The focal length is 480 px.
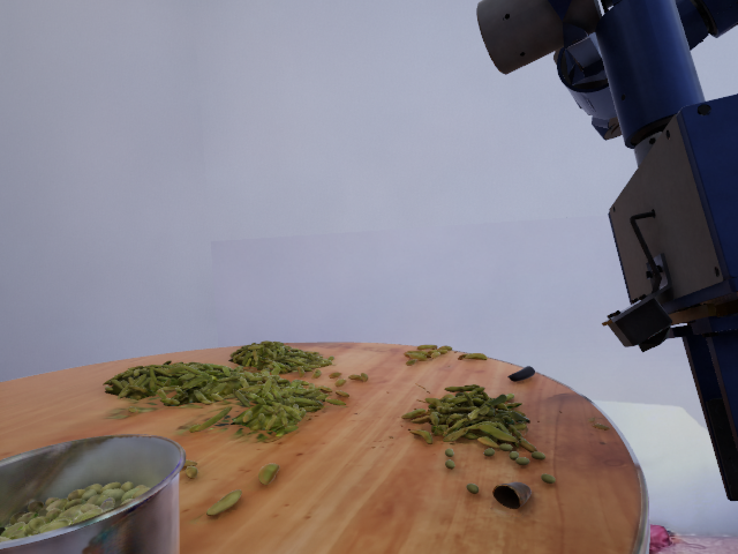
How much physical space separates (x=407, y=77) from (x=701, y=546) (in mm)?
1748

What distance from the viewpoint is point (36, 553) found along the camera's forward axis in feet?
0.803

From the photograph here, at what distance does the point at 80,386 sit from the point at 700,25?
1.104 metres

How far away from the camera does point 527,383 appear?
77.2 cm

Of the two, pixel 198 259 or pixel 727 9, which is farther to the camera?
pixel 198 259

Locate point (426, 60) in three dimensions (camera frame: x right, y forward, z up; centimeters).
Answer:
(18.9, 159.9, 71.5)

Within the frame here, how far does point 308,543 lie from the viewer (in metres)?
0.377

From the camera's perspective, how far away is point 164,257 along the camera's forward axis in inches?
70.24

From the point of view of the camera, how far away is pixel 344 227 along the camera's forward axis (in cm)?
167.3

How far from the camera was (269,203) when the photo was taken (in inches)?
67.32

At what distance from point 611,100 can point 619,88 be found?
171 mm

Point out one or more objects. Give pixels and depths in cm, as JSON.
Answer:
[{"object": "stray pod", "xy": [233, 499], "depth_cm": 43.8}]

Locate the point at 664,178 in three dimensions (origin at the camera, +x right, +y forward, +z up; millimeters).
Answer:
(147, 240, 49)

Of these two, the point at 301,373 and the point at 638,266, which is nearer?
the point at 638,266

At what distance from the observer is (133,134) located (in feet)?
5.826

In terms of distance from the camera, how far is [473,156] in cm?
159.2

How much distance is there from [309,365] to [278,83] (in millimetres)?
1136

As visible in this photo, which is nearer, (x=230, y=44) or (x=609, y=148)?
(x=609, y=148)
